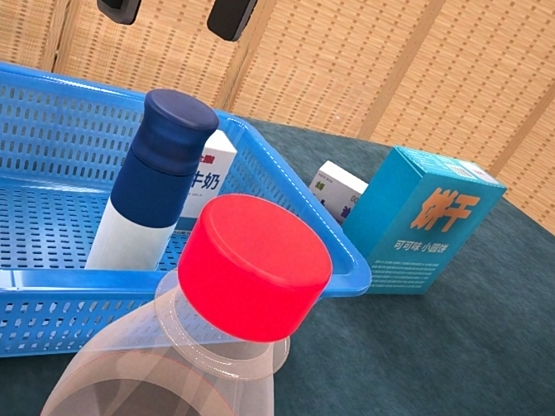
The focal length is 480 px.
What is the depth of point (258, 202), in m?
0.11
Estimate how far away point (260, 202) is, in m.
0.11
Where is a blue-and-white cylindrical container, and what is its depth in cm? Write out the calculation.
Position in the image: (127, 216)
Endpoints: (105, 205), (172, 232)
Apparent size = sqrt((172 - 105)^2 + (232 - 205)^2) = 72 px
Physical size ≈ 4.8 cm
Distance from the camera = focal length * physical size / apparent size = 480 * 4.8 / 72 = 32.0 cm
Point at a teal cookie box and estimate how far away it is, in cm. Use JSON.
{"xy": [401, 238], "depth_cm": 49.2}
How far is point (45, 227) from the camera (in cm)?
41.5
